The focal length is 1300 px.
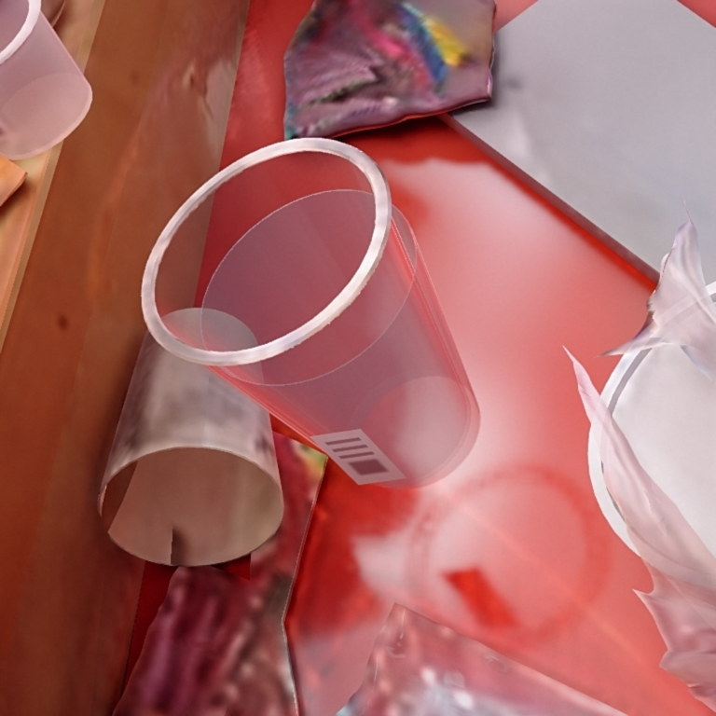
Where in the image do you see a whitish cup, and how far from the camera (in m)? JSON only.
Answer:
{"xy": [197, 488], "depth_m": 0.535}

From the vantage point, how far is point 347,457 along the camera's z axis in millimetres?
439

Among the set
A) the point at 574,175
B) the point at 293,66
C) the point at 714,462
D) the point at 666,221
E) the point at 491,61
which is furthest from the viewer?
the point at 293,66

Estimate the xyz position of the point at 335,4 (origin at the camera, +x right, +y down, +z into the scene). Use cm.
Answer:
(-1.2, -18.5, 68.0)

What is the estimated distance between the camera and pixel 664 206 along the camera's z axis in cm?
50.3

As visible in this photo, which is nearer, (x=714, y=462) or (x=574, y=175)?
(x=714, y=462)

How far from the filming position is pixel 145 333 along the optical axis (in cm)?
54.0

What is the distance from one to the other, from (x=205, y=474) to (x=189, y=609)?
2.41 inches

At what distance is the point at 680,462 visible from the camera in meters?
0.310

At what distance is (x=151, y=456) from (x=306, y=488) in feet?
0.230

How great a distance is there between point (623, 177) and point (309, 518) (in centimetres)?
18.5

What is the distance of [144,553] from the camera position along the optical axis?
506 millimetres

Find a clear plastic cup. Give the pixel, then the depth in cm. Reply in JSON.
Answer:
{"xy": [428, 394], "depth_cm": 44.5}

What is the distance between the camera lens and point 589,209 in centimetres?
51.9

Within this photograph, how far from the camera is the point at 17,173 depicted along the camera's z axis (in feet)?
1.545

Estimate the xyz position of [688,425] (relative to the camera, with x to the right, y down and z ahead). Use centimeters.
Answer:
(8.0, 1.6, 31.5)

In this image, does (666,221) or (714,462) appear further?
(666,221)

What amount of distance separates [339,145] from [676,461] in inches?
7.13

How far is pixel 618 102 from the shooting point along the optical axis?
545mm
